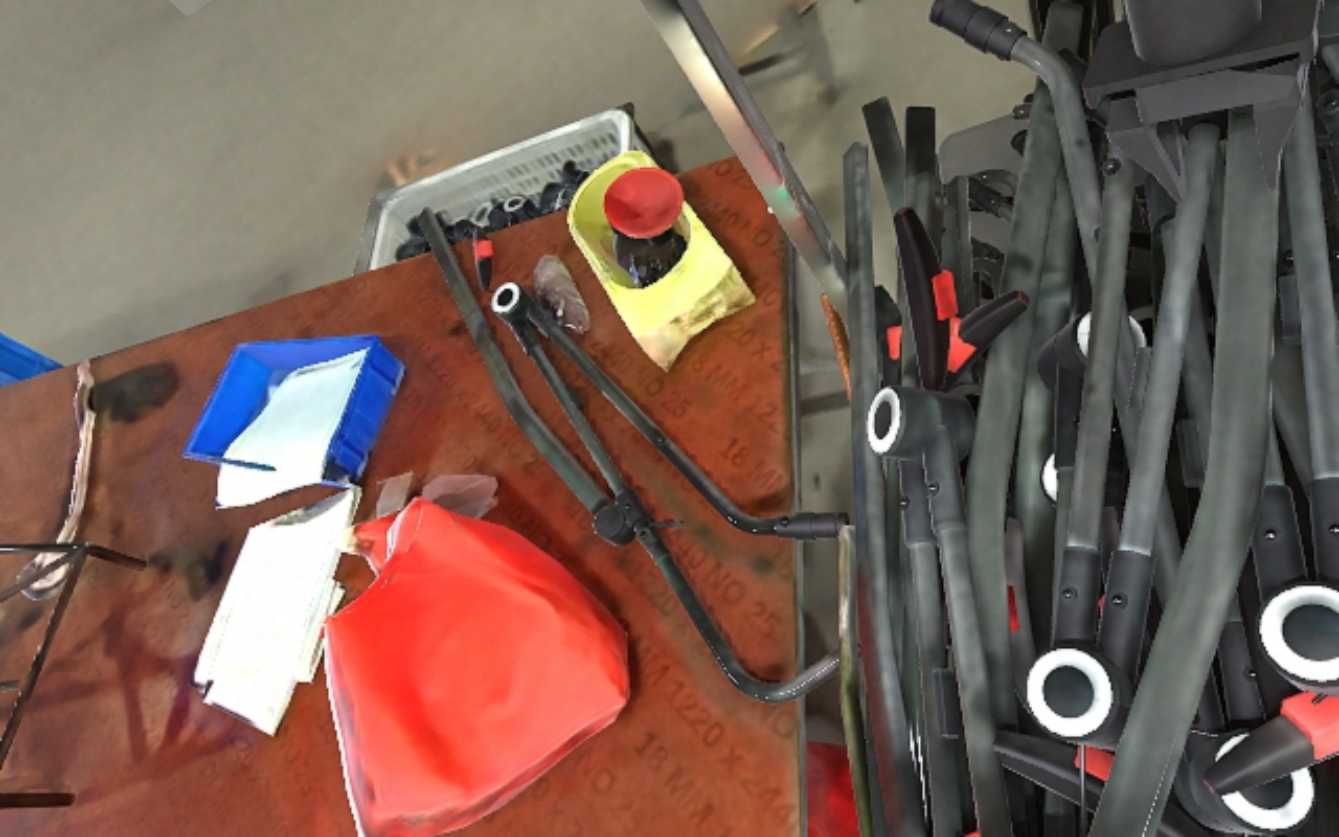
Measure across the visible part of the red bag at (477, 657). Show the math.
Actual span ≈ 35.7 cm
Opposite edges: (328, 685), (625, 630)
Span in the image = √((625 − 328)² + (685 − 630)²) = 302 px
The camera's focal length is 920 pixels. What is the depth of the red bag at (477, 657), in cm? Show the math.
Depth = focal length × actual span ÷ span in the image = 920 × 35.7 ÷ 302 = 108.8 cm
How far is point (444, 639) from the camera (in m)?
1.020
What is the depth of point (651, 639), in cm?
101.0
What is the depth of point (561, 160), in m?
1.891
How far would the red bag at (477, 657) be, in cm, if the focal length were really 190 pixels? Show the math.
Depth = focal length × actual span ÷ span in the image = 190 × 35.7 ÷ 302 = 22.5 cm
